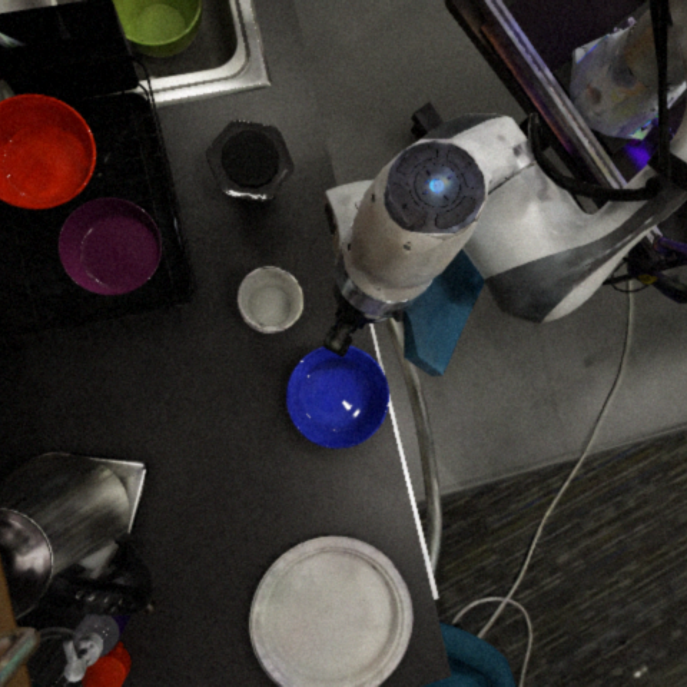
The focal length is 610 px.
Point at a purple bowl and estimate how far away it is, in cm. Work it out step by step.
Pixel: (102, 242)
Edge pixels: (110, 197), (110, 296)
Apparent size = 296 - 197 = 99 px
Actual size ~ 12.1 cm
Depth = focal length * actual size / apparent size = 610 * 12.1 / 99 = 74.6 cm
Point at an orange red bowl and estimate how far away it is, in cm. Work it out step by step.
Pixel: (56, 145)
Edge pixels: (32, 94), (32, 208)
Apparent size = 208 - 94 = 114 px
Actual size ~ 13.6 cm
Depth = focal length * actual size / apparent size = 610 * 13.6 / 114 = 72.8 cm
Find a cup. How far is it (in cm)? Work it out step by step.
Pixel: (261, 305)
Edge pixels: (247, 276), (294, 323)
Apparent size = sqrt((294 - 247)**2 + (323 - 276)**2) = 66 px
Actual size ~ 8.3 cm
Depth = focal length * actual size / apparent size = 610 * 8.3 / 66 = 76.7 cm
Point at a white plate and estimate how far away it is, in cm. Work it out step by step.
Pixel: (325, 607)
Edge pixels: (250, 611), (412, 611)
Apparent size = 412 - 250 = 162 px
Actual size ~ 22.2 cm
Depth = focal length * actual size / apparent size = 610 * 22.2 / 162 = 83.6 cm
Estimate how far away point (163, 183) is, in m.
0.826
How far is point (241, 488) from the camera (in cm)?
85.0
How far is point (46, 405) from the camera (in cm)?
81.7
